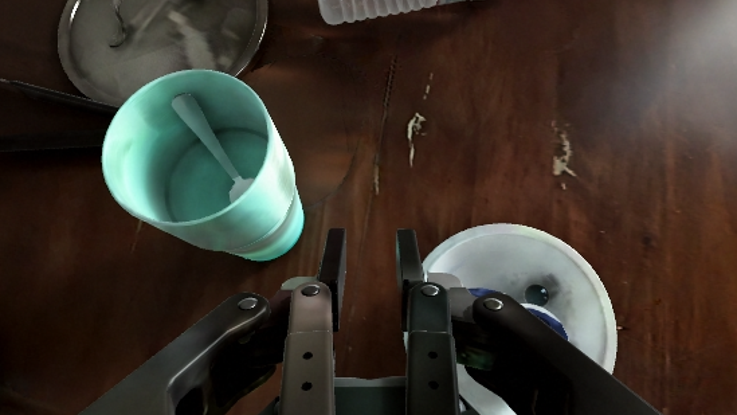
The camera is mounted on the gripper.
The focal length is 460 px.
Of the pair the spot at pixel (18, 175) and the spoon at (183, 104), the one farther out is the spot at pixel (18, 175).
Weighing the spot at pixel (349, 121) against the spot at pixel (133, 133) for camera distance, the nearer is the spot at pixel (133, 133).
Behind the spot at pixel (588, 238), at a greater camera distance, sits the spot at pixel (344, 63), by 2.4 in.
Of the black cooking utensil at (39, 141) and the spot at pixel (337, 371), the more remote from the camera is the black cooking utensil at (39, 141).
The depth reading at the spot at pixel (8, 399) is 13.1 in.
